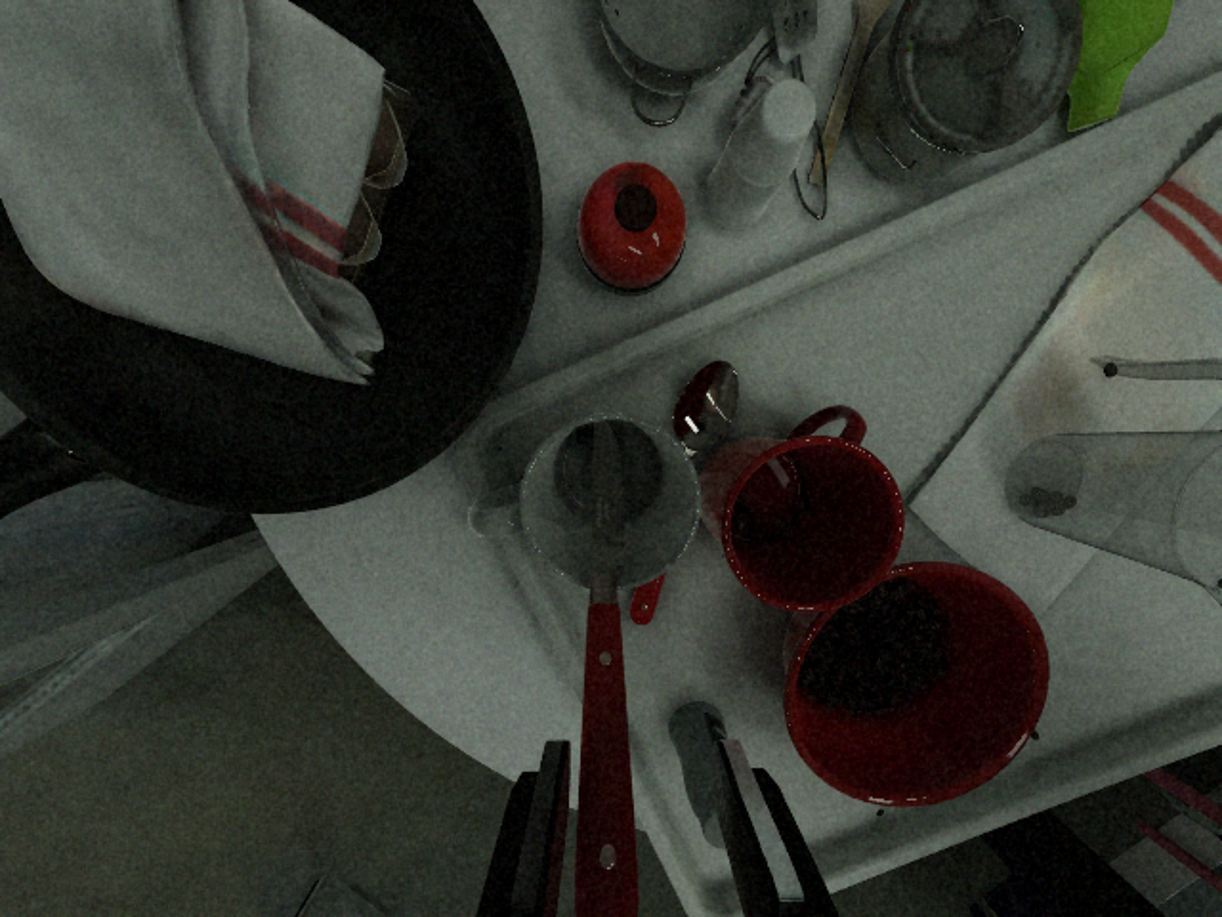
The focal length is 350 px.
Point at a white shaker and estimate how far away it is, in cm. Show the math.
Location: (762, 163)
Edge pixels: (729, 136), (792, 173)
Size in the image = √((792 − 729)² + (173 − 136)²) = 73 px
Physical size ≈ 3.9 cm
Depth = focal length × physical size / size in the image = 350 × 3.9 / 73 = 18.7 cm
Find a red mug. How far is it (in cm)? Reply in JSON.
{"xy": [823, 495], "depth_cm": 23.1}
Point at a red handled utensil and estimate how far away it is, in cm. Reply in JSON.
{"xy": [606, 881], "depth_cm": 9.5}
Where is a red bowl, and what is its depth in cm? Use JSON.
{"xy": [888, 765], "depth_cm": 24.4}
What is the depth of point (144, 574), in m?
0.568
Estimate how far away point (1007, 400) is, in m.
0.245
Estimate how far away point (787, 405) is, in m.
0.247
